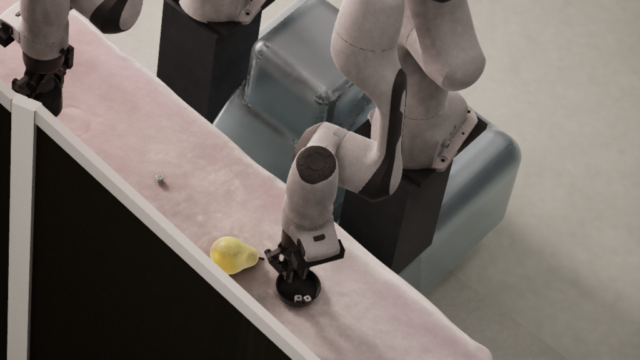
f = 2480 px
[request] Where along the depth axis is the yellow pear at pixel (233,256), counting from the camera? Tell me briefly.
[reply] Roughly 4.48 m.
[request] Point (269,307) vs point (227,352): is the first one nearer the camera? (yes/no)
[reply] no
[request] point (245,284) further than 11 m from cam
(yes/no)
[reply] no
[request] depth from camera for point (112,154)
Tell me briefly.
[reply] 4.66 m, roughly.
